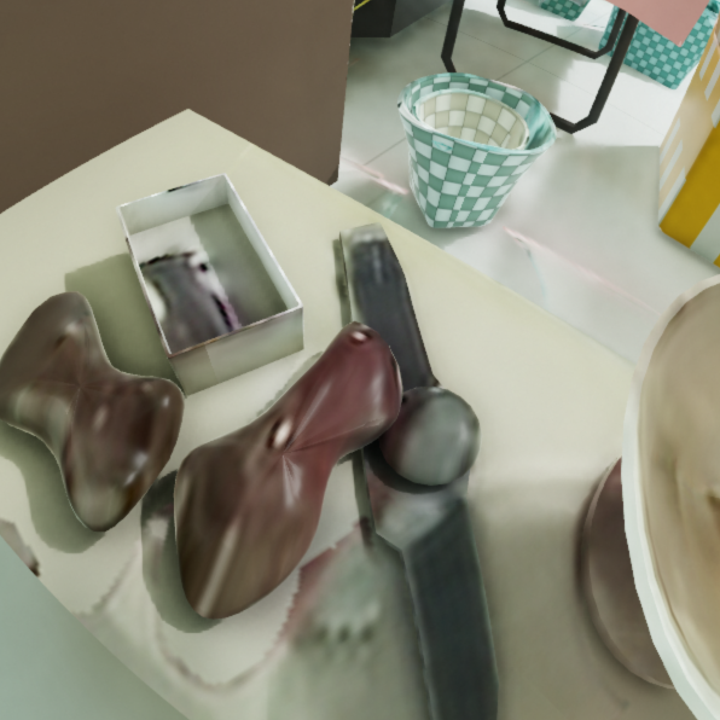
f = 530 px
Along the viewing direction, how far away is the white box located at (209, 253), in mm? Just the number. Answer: 213
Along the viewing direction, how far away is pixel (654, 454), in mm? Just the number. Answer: 129
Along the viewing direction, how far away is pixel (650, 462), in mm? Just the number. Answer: 127
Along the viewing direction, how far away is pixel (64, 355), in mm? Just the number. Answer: 164
